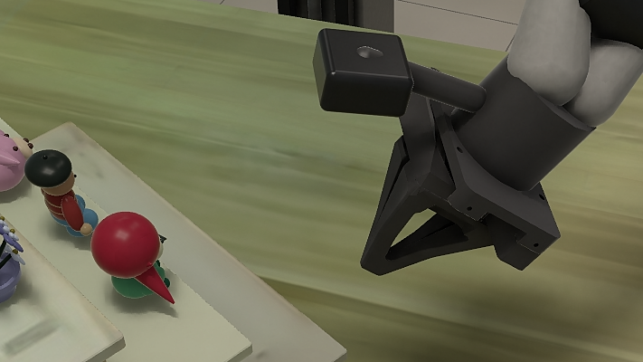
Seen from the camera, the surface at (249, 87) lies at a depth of 92.3cm.
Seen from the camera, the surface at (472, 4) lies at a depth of 234.3cm.
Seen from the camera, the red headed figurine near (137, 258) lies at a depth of 57.2cm.
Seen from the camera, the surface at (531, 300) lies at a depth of 73.9cm.
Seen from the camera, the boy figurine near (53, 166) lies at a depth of 60.8cm.
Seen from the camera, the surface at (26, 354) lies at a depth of 50.4cm.
